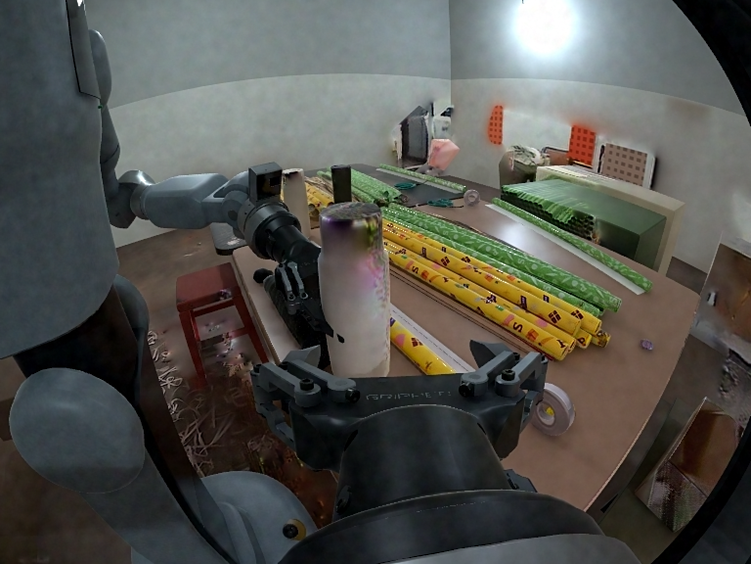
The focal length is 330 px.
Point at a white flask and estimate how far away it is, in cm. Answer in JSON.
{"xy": [355, 253], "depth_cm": 28.0}
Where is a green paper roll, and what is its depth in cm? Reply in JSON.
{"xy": [580, 251], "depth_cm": 80.7}
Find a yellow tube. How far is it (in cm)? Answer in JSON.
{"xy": [558, 318], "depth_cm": 48.2}
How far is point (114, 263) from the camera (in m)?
0.273
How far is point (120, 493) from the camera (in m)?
0.241
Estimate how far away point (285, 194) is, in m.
0.852
